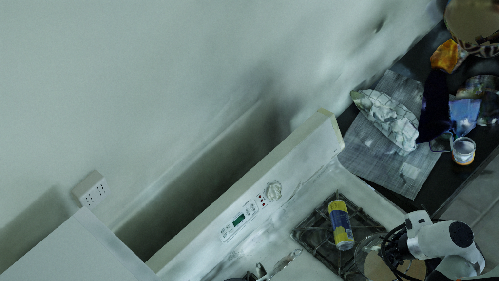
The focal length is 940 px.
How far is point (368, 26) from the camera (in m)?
3.182
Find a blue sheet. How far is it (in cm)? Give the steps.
Position in the image: (459, 112)
Endpoints: (451, 120), (478, 115)
Size in the image = sqrt((478 - 451)^2 + (120 - 115)^2) = 27 px
Physical size ≈ 9.4 cm
Depth = focal length * physical size / size in the image = 940 * 9.4 / 27 = 327.3 cm
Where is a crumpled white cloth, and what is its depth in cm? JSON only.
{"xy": [402, 133], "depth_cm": 323.0}
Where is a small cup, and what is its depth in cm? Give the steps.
Position in the image: (459, 151)
Endpoints: (461, 165), (465, 137)
Size in the image = sqrt((465 - 461)^2 + (165 - 137)^2) = 28 px
Physical size ≈ 9.7 cm
Depth = focal length * physical size / size in the image = 940 * 9.7 / 28 = 325.6 cm
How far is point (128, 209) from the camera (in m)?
2.719
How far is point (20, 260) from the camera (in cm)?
226.7
